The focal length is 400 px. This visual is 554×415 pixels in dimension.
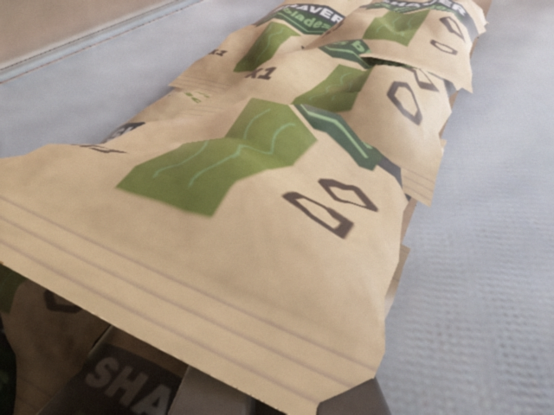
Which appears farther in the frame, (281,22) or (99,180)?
(281,22)

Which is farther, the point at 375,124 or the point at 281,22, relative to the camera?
the point at 281,22

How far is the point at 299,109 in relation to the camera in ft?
0.276

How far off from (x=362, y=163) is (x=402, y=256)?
47 mm

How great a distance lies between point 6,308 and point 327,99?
0.305 ft

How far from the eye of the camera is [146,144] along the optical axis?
7.5 cm

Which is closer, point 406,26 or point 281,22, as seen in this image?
point 406,26

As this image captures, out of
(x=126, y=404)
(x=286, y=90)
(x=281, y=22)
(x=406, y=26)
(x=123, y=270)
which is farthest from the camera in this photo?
(x=281, y=22)

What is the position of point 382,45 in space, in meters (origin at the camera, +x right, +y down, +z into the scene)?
(0.037, -0.058, 0.140)

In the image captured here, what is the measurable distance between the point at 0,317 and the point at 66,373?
0.025m

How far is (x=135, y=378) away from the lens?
7.9cm

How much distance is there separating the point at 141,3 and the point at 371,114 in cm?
20.8

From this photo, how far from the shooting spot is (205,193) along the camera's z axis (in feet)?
0.169

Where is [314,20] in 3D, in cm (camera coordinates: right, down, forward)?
(1.9, -9.6, 20.3)

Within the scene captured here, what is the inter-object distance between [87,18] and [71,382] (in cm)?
21.1

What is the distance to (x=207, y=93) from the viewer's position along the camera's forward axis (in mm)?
171

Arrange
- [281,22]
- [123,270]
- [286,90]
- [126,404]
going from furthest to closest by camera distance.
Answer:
[281,22], [286,90], [126,404], [123,270]

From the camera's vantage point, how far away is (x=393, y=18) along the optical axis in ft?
0.543

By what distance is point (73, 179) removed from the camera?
0.056 meters

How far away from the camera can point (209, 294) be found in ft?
0.139

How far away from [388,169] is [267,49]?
0.370 feet

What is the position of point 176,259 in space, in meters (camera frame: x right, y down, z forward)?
(-0.012, 0.006, 0.047)

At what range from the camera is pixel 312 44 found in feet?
0.520
